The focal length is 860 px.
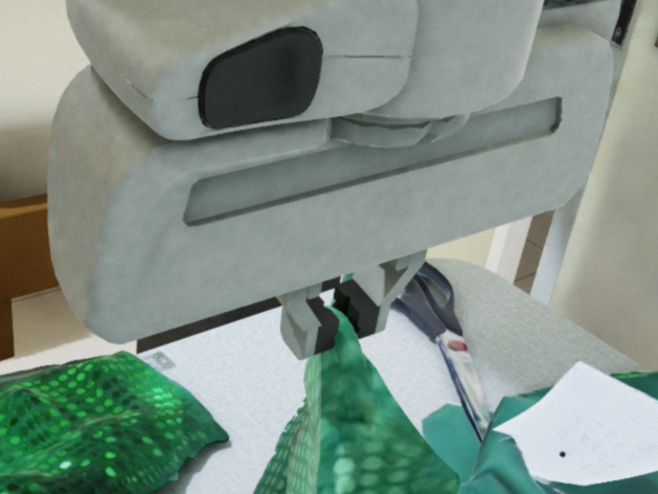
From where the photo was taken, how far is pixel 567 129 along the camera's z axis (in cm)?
30.9

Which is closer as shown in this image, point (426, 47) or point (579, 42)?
point (426, 47)

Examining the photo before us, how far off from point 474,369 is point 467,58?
1.462 ft

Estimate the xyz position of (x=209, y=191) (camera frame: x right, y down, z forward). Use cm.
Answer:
(-3.3, -1.6, 23.9)

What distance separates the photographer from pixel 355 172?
0.873 feet

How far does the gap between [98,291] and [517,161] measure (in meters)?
0.153

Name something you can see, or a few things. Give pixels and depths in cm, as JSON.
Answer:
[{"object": "white paper slip", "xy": [563, 448], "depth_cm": 52.1}, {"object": "black handled scissors", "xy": [431, 320], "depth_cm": 68.1}]

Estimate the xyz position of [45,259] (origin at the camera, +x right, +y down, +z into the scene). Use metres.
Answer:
(-0.561, 0.024, 1.700)

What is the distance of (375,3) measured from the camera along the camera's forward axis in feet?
0.667

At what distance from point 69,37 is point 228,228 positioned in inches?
71.42

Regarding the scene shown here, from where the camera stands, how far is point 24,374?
23.27 inches

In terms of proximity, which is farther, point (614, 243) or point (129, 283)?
point (614, 243)

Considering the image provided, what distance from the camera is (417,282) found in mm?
733

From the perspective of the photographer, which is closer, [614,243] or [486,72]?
[486,72]

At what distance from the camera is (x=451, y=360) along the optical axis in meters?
0.644

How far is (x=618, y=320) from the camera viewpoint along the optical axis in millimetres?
908

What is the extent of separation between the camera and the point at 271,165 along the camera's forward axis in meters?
0.246
